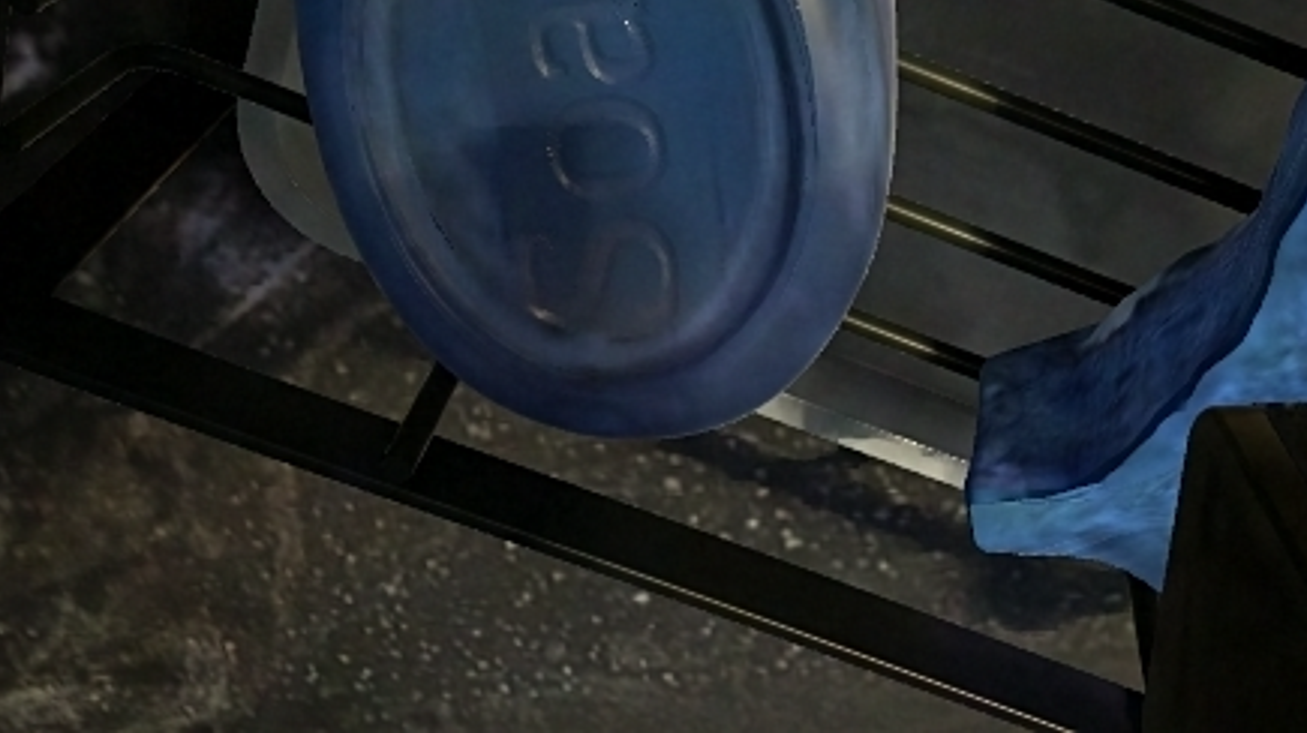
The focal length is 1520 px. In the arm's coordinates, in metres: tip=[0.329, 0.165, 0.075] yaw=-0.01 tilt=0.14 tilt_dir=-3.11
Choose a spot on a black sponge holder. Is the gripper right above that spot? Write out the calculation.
Black sponge holder: pixel (70, 217)
Going straight down, the gripper lands at: (684, 32)
Gap right in the image ~ -0.070 m
Gap up in the image ~ -0.030 m
Image right, in the arm's axes = (cos(yaw), sin(yaw)) = (cos(-0.01), sin(-0.01)) = (1.000, -0.010)
Image up, in the arm's axes = (-sin(yaw), cos(yaw)) = (0.010, 1.000)
Move = gap right * image right + gap up * image up = -0.070 * (1.000, -0.010) + (-0.030) * (0.010, 1.000) = (-0.070, -0.029) m
Goal = tip + move = (0.329, 0.165) + (-0.070, -0.029) = (0.259, 0.136) m
Distance to move = sqrt((-0.070)**2 + (-0.029)**2) = 0.076 m
Lined up (within 0.02 m)? 0.076 >= 0.02, so no
